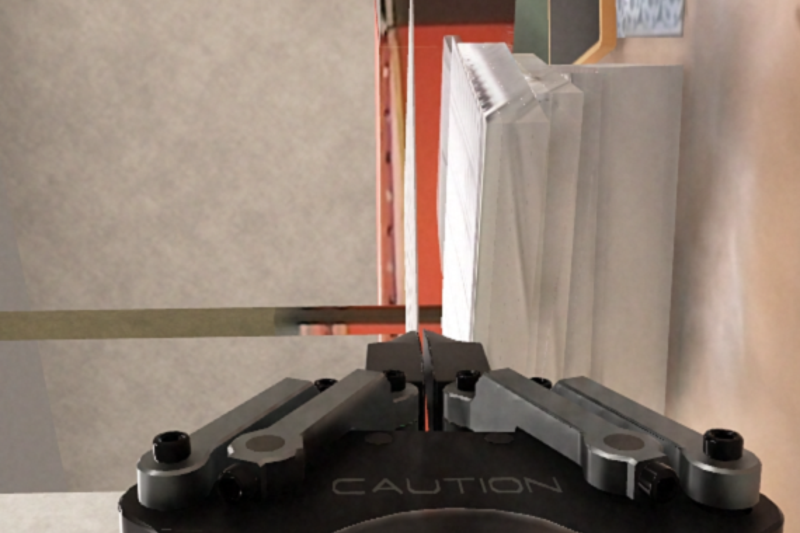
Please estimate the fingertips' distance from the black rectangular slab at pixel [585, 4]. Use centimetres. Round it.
38 centimetres
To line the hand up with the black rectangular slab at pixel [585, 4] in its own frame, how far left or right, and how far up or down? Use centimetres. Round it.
right 12 centimetres and up 12 centimetres
